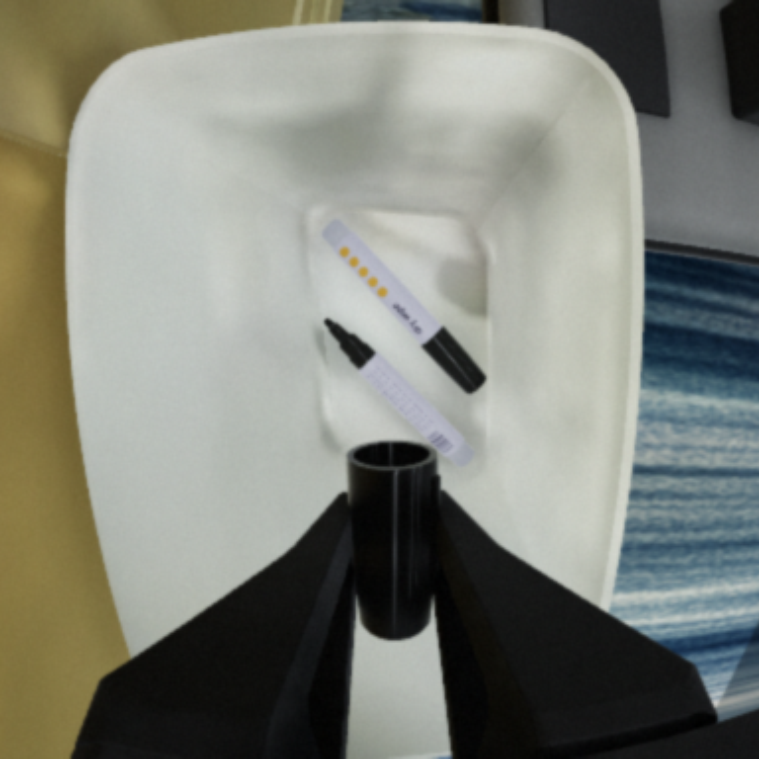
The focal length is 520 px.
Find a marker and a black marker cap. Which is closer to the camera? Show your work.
Marker: pixel (420, 406), depth ≈ 30.5 cm
Black marker cap: pixel (382, 503), depth ≈ 9.5 cm
Comparison: 9.5 < 30.5
Closer to the camera: black marker cap
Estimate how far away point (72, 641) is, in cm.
13.3
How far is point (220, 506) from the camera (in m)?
0.200
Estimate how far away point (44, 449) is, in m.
0.123
